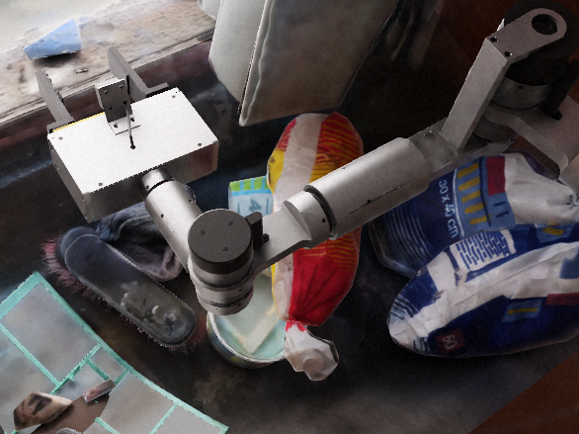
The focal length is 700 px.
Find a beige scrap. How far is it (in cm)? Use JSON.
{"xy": [32, 414], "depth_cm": 80.4}
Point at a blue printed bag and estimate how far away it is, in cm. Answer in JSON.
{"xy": [560, 291], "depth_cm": 80.0}
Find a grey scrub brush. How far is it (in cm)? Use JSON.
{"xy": [87, 252], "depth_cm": 85.0}
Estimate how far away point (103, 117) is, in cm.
68.1
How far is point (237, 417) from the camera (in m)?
0.868
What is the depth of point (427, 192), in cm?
91.5
